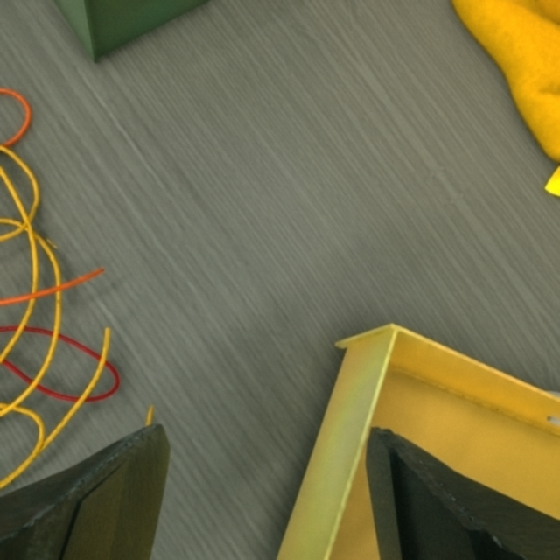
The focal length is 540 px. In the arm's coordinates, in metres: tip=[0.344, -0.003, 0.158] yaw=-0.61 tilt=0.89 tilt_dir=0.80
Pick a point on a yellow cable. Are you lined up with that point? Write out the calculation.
Yellow cable: at (13, 475)
Spot straight below the gripper: (228, 412)
Offset right in the picture ≈ -0.079 m
Offset up in the picture ≈ -0.021 m
Picture right, in the arm's axes = (cos(yaw), sin(yaw)) = (cos(-0.61), sin(-0.61)) = (0.820, -0.573)
Picture up, in the arm's axes = (-sin(yaw), cos(yaw)) = (0.573, 0.820)
Move = offset right · picture right + offset up · picture up = -0.079 · (0.820, -0.573) + (-0.021) · (0.573, 0.820) = (-0.077, 0.028) m
Target = tip + move = (0.344, -0.003) + (-0.077, 0.028) = (0.267, 0.025) m
Length of the move = √((-0.077)² + 0.028²) = 0.082 m
Lined up (within 0.02 m)? 0.082 ≥ 0.02, so no
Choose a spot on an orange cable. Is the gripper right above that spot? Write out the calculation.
Orange cable: at (95, 273)
Spot straight below the gripper: (228, 412)
Offset right in the picture ≈ -0.055 m
Offset up in the picture ≈ 0.053 m
Picture right, in the arm's axes = (cos(yaw), sin(yaw)) = (cos(-0.61), sin(-0.61)) = (0.820, -0.573)
Picture up, in the arm's axes = (-sin(yaw), cos(yaw)) = (0.573, 0.820)
Move = offset right · picture right + offset up · picture up = -0.055 · (0.820, -0.573) + 0.053 · (0.573, 0.820) = (-0.015, 0.075) m
Target = tip + move = (0.344, -0.003) + (-0.015, 0.075) = (0.329, 0.072) m
Length of the move = √((-0.015)² + 0.075²) = 0.076 m
Lined up (within 0.02 m)? 0.076 ≥ 0.02, so no
